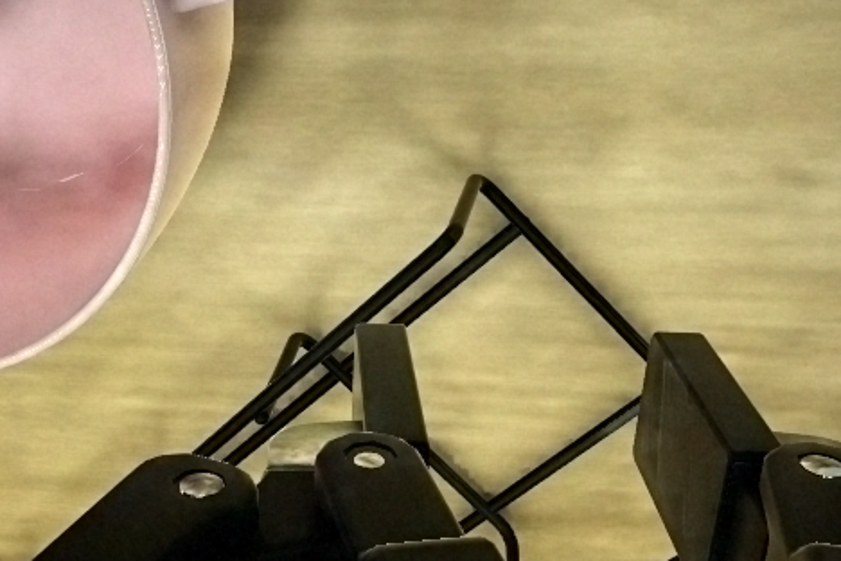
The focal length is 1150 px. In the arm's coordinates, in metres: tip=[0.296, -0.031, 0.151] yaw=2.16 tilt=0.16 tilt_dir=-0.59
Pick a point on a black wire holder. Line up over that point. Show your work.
Black wire holder: pixel (385, 293)
Going straight down, the gripper lands at: (525, 129)
Offset right in the picture: about -0.027 m
Offset up in the picture: about -0.023 m
Picture right, in the arm's axes = (cos(yaw), sin(yaw)) = (cos(2.16), sin(2.16)) = (-0.556, 0.831)
Picture up, in the arm's axes = (-sin(yaw), cos(yaw)) = (-0.831, -0.556)
Move = offset right * picture right + offset up * picture up = -0.027 * (-0.556, 0.831) + (-0.023) * (-0.831, -0.556) = (0.034, -0.010) m
Goal = tip + move = (0.296, -0.031) + (0.034, -0.010) = (0.330, -0.041) m
Length of the move = sqrt(0.034^2 + (-0.010)^2) = 0.035 m
Lined up before moving (within 0.02 m)? 0.035 >= 0.02, so no
